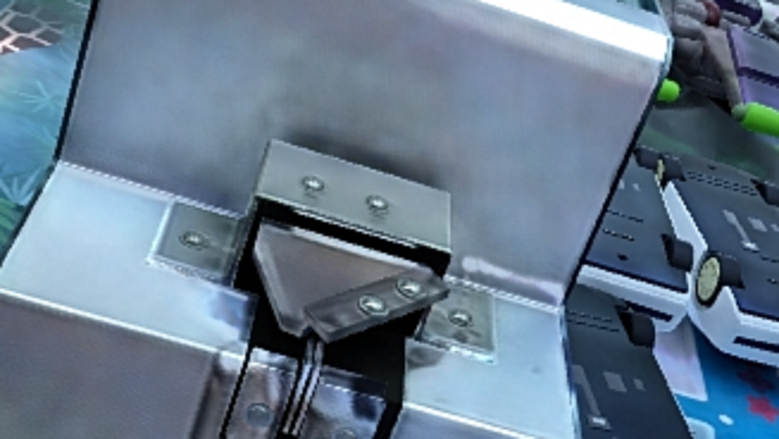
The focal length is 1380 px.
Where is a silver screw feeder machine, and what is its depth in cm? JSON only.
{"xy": [318, 349], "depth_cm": 27.2}
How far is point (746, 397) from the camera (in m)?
0.48
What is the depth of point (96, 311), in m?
0.26
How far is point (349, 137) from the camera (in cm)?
30.5
